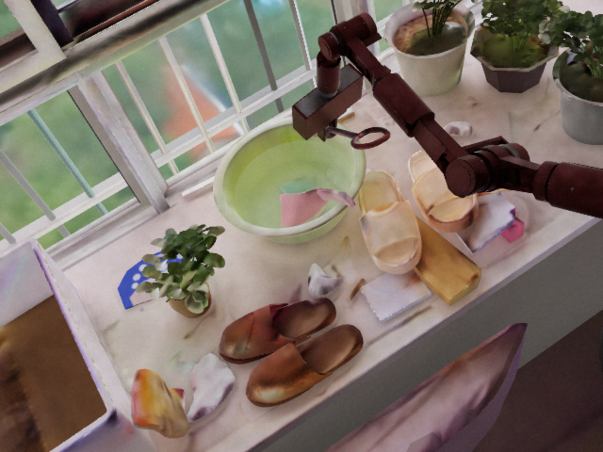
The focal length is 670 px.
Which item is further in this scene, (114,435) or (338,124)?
(338,124)

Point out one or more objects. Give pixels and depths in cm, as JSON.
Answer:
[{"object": "potted plant", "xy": [439, 41], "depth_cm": 170.0}, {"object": "beige slipper", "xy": [386, 228], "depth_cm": 144.2}, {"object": "brown slipper", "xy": [284, 372], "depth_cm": 134.3}, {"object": "lilac notebook", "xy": [381, 294], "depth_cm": 145.4}]

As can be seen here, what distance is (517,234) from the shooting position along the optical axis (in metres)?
1.46

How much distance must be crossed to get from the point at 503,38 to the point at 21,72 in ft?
3.82

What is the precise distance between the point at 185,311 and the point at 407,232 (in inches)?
20.43

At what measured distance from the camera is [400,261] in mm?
1442

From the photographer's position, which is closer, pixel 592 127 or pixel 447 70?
pixel 592 127

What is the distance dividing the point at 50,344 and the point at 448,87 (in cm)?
117.1

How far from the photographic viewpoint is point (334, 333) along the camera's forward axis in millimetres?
1419

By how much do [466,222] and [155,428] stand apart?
751 millimetres

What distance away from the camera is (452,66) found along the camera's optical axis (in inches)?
67.19

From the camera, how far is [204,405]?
137.4 centimetres

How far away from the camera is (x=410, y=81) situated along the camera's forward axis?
177.4cm

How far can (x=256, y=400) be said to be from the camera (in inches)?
53.41

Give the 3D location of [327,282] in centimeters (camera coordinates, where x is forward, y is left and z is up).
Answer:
(146.5, -5.6, -12.2)

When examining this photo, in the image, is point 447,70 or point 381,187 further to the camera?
point 447,70

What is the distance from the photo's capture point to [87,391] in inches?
55.66

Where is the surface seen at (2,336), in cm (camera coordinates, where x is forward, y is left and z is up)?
(155.5, 69.1, -25.6)
